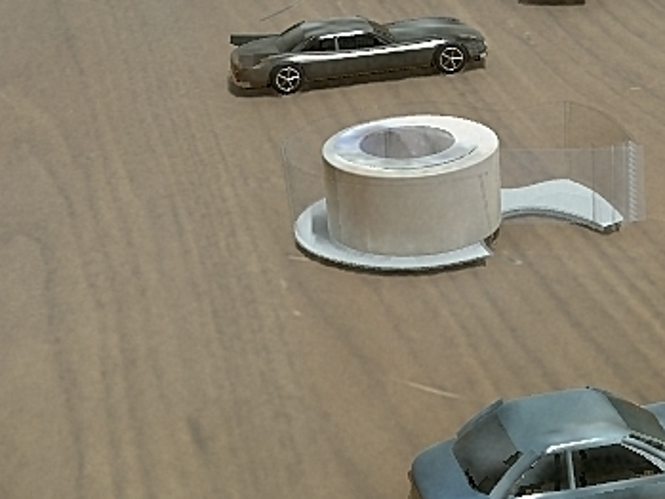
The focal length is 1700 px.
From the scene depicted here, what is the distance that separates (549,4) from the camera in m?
0.59

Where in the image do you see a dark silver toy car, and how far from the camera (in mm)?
(395,50), 520 mm

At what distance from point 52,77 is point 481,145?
0.20m

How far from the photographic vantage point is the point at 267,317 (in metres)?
0.38

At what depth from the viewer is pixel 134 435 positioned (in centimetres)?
33.3

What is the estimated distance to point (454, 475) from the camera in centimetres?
28.5

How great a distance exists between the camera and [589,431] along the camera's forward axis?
0.920 feet

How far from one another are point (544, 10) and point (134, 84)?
0.479ft

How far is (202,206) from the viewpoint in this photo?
1.442ft

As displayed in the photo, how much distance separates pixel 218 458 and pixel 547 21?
29.0 centimetres

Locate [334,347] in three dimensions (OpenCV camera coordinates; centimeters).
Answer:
(0.0, 2.1, 36.0)

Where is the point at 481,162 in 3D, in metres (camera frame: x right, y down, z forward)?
(0.034, -0.020, 0.393)

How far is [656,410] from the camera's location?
29.8 cm

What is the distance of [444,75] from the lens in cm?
52.5
